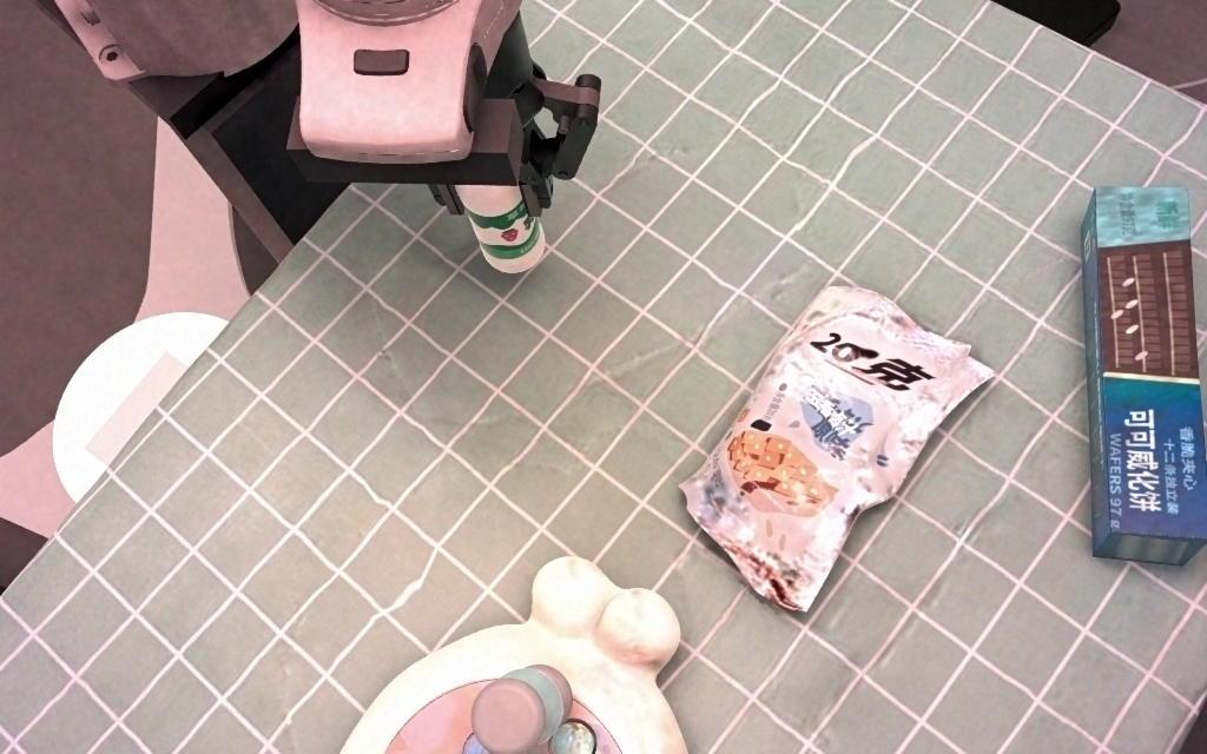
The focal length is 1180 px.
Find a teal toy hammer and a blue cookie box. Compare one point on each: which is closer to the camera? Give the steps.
Teal toy hammer: pixel (512, 719), depth ≈ 52.7 cm
Blue cookie box: pixel (1139, 361), depth ≈ 63.7 cm
Depths: 52.7 < 63.7
Closer: teal toy hammer
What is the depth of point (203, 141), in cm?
88.5
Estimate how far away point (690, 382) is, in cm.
70.8
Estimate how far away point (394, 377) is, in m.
0.731
